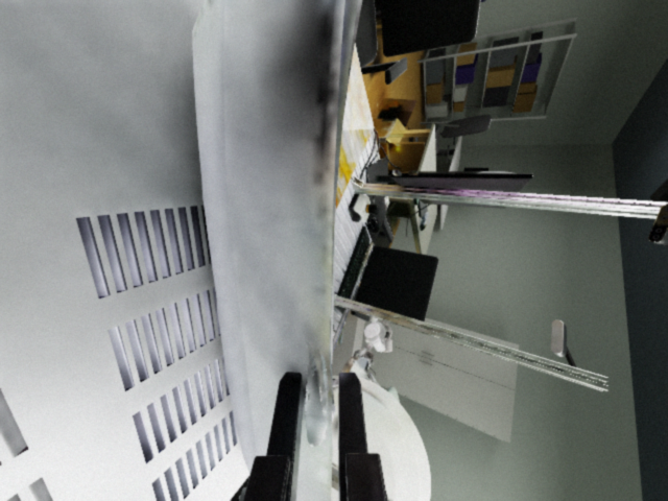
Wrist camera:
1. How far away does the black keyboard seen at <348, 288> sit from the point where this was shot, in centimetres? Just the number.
103.2
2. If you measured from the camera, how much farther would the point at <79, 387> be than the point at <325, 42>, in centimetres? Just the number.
4.9
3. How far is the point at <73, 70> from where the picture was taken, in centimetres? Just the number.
9.8
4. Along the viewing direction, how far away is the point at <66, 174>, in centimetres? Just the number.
10.1
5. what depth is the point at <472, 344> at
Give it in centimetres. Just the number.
69.9
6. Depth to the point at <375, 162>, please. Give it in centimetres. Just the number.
108.4
